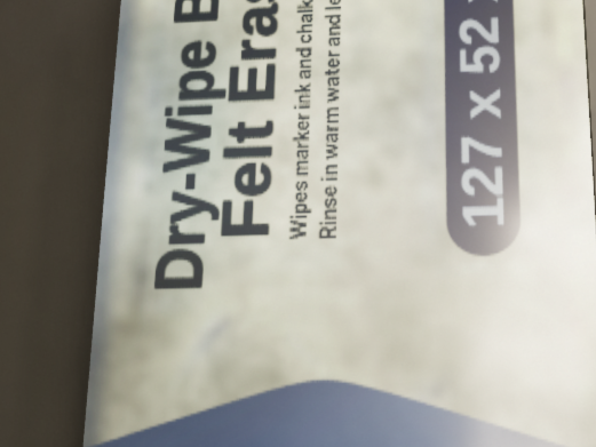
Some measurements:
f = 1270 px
How far into the scene is pixel 346,410, counting from the camera? Roughly is fine.

0.12 meters

Let me know the depth of pixel 246,169. Roughly is fine.

0.13 meters

distance camera pixel 579,101
Roughly is fine.

0.13 meters

Where along the depth axis is pixel 300,383, counting from the camera? Roughly is fine.

0.12 meters

How far is pixel 172,29 located from pixel 561,193? Roughly is fine.

0.04 meters

Roughly how far is pixel 273,404 from pixel 579,101 in the actual scene? Roughly is fine.

0.04 meters

Guess how far pixel 273,404 is from the lens. Roughly is fine.

0.12 meters

